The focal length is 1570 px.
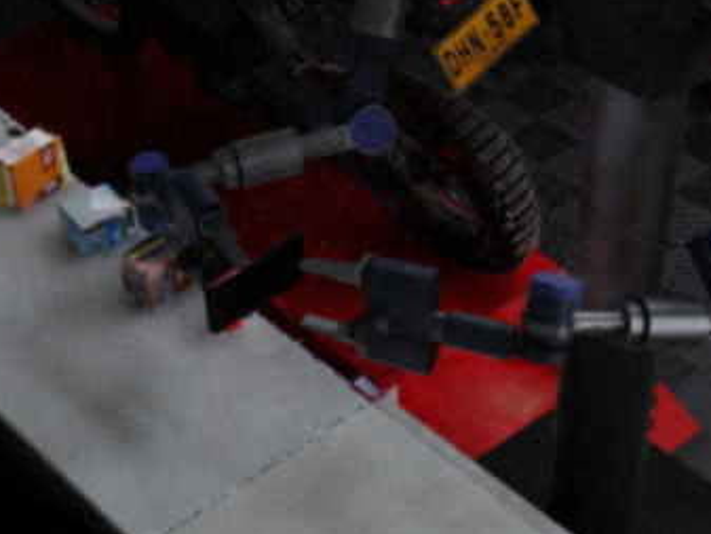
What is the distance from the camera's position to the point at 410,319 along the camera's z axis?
6.414 ft

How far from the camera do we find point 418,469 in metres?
2.09

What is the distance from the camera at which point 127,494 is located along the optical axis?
6.774 feet

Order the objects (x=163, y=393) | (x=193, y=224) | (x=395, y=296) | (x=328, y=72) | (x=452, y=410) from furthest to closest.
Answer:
(x=328, y=72), (x=452, y=410), (x=163, y=393), (x=193, y=224), (x=395, y=296)

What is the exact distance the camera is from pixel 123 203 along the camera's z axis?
246.4 cm

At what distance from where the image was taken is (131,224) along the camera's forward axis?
2.48 m

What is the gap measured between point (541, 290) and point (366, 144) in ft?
1.84

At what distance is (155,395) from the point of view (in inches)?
87.04

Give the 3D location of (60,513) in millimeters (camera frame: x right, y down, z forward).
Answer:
(-416, 348, 2188)

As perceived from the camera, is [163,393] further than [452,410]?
No

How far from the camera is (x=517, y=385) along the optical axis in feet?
11.73

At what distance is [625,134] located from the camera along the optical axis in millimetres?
2224

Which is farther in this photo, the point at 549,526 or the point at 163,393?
the point at 163,393

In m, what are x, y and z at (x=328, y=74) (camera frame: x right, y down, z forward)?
(-0.066, -0.460, 3.762)

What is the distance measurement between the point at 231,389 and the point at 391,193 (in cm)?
141.5

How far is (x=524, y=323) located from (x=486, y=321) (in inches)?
2.13

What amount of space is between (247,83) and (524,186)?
2.660ft
